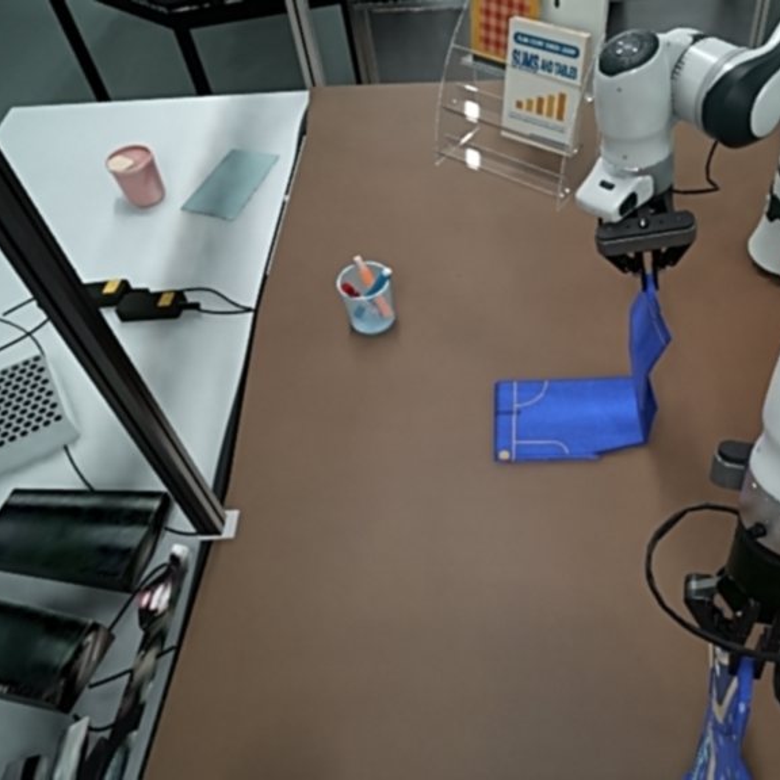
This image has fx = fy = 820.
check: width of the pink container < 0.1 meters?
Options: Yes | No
Yes
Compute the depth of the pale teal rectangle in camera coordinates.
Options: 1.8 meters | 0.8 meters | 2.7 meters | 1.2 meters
1.8 meters
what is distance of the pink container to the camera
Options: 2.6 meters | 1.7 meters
1.7 meters
